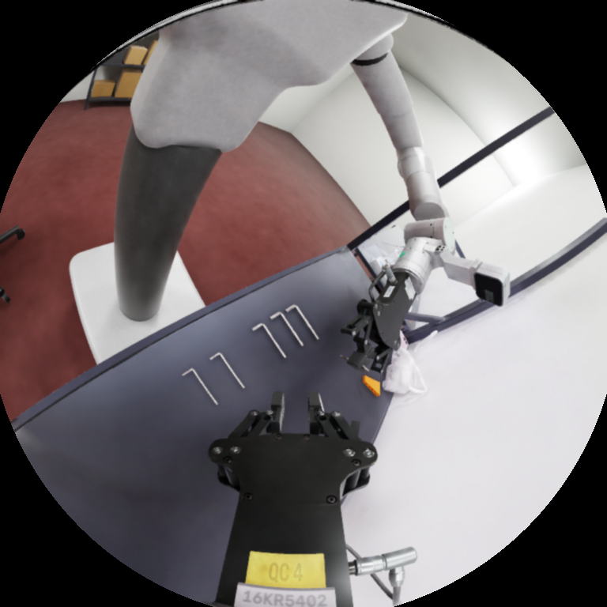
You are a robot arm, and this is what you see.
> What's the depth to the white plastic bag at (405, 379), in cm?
46.8
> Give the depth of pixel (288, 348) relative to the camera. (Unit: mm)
354
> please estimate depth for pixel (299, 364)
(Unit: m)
0.355
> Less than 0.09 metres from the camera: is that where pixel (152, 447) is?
No
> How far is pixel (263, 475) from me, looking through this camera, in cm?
7.9
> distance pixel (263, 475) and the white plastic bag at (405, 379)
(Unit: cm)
48.2
